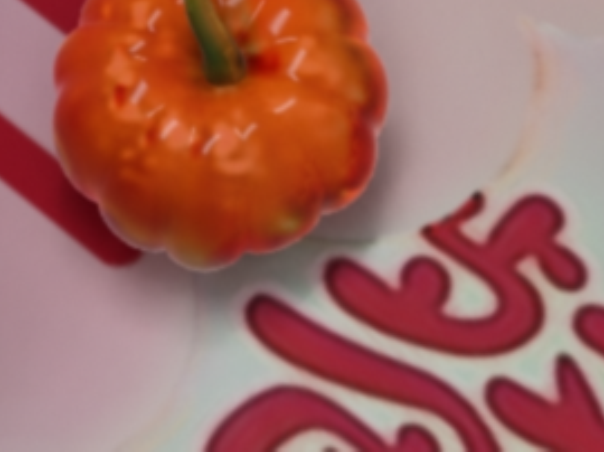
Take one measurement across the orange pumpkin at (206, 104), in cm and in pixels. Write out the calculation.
True size ≈ 8.7 cm
Endpoints: (80, 189), (360, 3)
Apparent size = √((360 − 80)² + (189 − 3)²) = 336 px
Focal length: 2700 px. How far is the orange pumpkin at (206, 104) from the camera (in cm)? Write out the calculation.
Distance from the camera = focal length × true size ÷ apparent size = 2700 × 8.7 ÷ 336 = 69.9 cm
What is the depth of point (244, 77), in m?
0.688
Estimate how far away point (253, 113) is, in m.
0.679
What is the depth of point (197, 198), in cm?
67.5
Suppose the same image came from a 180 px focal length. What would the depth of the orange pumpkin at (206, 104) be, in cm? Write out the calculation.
Distance from the camera = focal length × true size ÷ apparent size = 180 × 8.7 ÷ 336 = 4.7 cm
